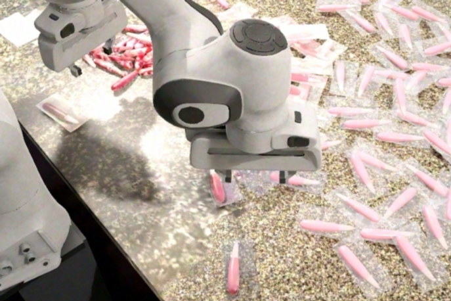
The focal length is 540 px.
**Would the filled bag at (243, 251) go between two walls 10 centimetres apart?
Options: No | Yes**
Yes

